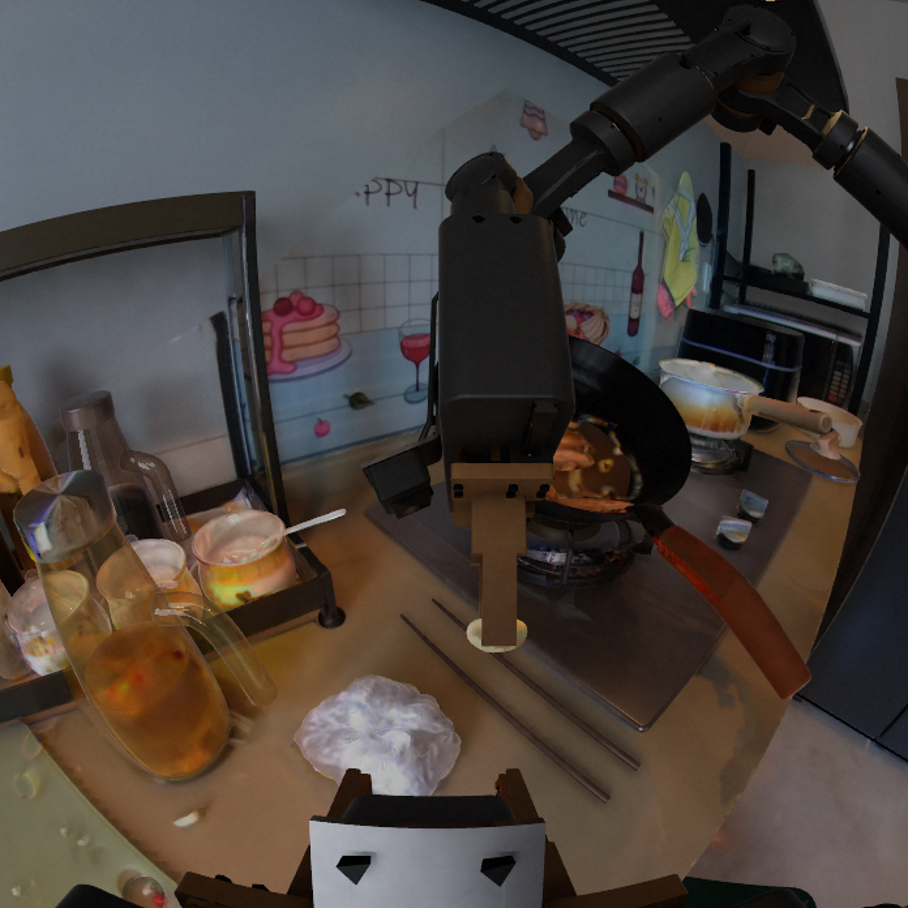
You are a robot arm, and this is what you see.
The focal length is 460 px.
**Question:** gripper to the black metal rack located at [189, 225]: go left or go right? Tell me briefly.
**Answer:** Hmm, left.

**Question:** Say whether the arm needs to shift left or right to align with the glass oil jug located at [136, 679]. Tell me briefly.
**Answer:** Confirmed: left.

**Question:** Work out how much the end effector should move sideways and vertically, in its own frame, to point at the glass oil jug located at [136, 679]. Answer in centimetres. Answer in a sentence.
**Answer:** You'd move 16.4 cm left and 2.3 cm down.

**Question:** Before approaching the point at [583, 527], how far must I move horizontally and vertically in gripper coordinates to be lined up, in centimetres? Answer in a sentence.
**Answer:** The sideways and vertical offset from the gripper's axis to the point at [583, 527] is 15.5 cm right and 2.3 cm up.

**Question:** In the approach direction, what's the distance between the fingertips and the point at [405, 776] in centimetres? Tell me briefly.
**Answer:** 11.5 cm ahead.

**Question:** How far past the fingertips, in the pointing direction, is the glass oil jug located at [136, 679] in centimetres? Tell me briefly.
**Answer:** Around 8.2 cm forward.

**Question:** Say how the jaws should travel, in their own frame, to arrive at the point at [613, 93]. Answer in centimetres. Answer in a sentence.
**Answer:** Shift 13.0 cm right, 36.4 cm up and 13.5 cm forward.

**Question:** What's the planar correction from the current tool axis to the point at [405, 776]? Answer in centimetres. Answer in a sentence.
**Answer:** Aligning the claw with the point at [405, 776] in the gripper's own frame takes 1.8 cm left and 9.2 cm down.

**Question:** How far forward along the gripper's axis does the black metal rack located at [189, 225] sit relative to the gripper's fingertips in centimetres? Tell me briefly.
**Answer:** 17.5 cm forward.

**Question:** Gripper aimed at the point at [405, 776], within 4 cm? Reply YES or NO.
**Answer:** NO

